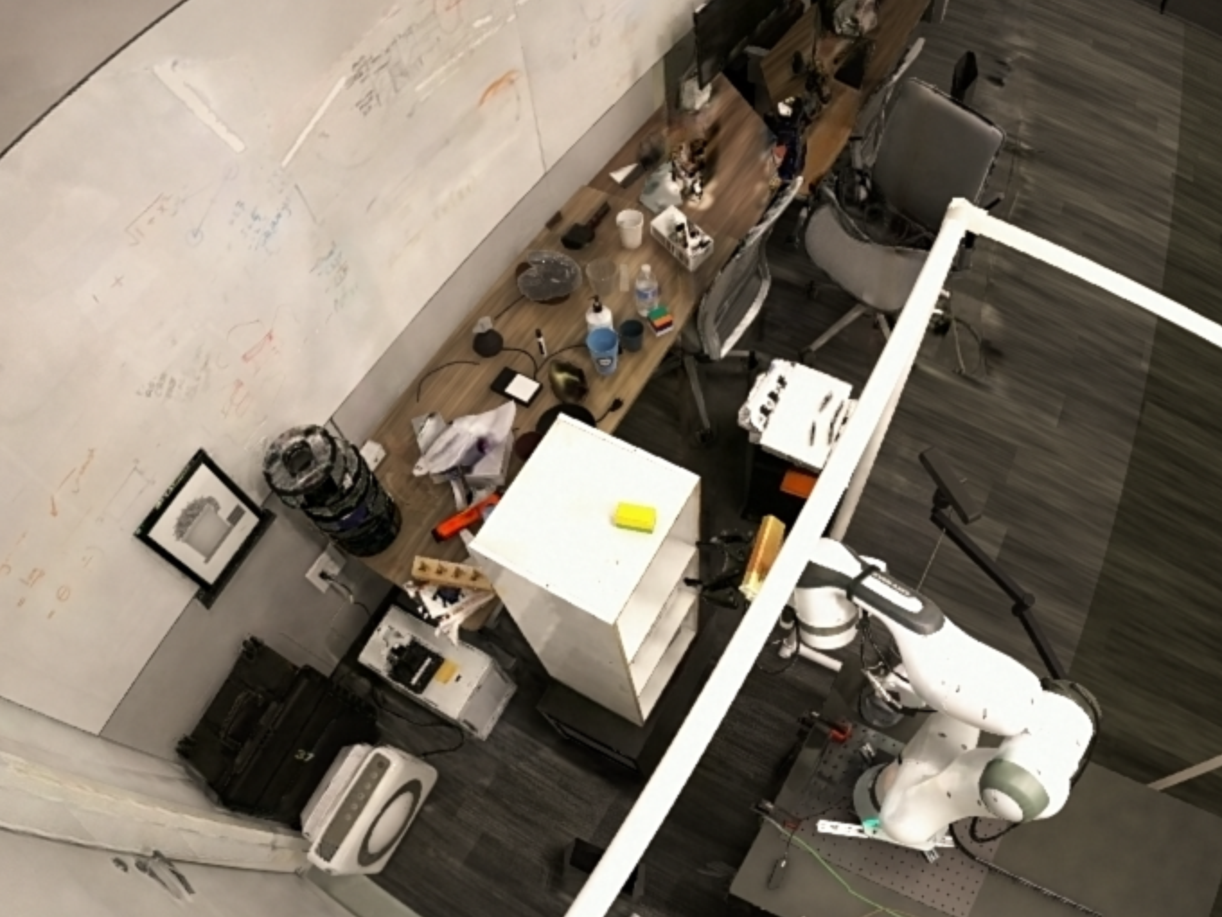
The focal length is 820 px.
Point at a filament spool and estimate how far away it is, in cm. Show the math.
Pixel: (284, 471)
Edges: (276, 495), (334, 437)
Size in the image = √((334 - 276)² + (495 - 437)²) = 82 px
Physical size ≈ 19.5 cm
Depth = focal length · physical size / size in the image = 820 · 19.5 / 82 = 195.0 cm
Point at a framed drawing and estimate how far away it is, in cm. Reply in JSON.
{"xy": [209, 520], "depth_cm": 184.0}
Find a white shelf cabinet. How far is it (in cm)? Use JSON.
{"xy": [527, 545], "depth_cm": 140.4}
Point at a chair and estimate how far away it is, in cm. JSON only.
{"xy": [849, 241], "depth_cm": 292.9}
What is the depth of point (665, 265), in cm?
260.4
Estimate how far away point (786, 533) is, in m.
2.89
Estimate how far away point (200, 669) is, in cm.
204.3
